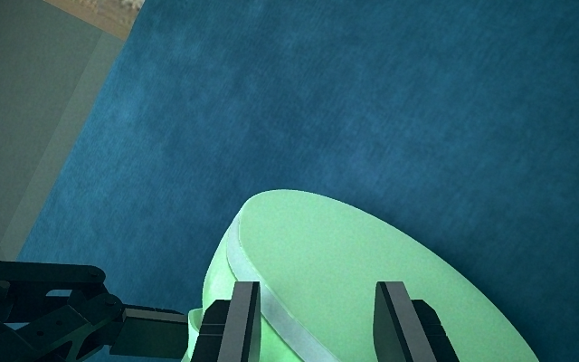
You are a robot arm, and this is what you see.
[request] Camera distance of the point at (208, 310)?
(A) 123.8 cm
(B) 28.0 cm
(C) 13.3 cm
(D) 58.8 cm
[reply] (C) 13.3 cm
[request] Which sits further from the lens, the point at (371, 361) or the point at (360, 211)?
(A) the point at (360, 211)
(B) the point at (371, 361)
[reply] (A) the point at (360, 211)
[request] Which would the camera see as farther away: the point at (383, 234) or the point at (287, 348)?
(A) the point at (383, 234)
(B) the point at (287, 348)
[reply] (A) the point at (383, 234)
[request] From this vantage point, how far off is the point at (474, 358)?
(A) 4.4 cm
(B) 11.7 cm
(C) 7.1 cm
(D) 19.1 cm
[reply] (D) 19.1 cm
